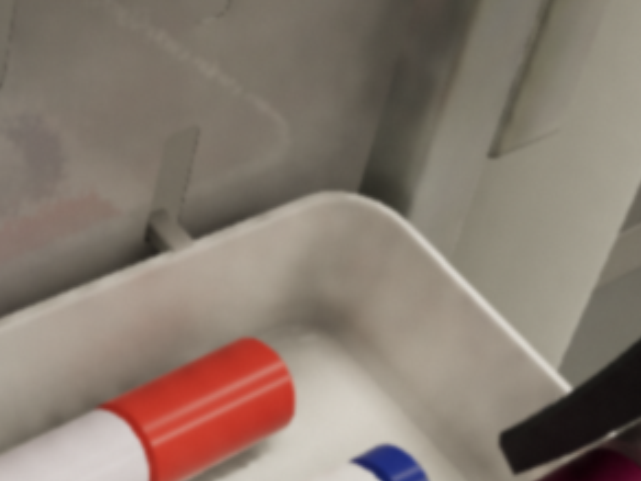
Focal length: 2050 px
depth to pixel (181,9) (cm)	29
estimated 3D distance, pixel (31,198) to pixel (356,18) (cm)	6
pixel (356,18) depth estimate (cm)	32
depth at pixel (358,326) (cm)	34
straight-line distance pixel (181,9) to pixel (293,34) (cm)	3
3D dist pixel (558,266) to pixel (16,328) (cm)	86
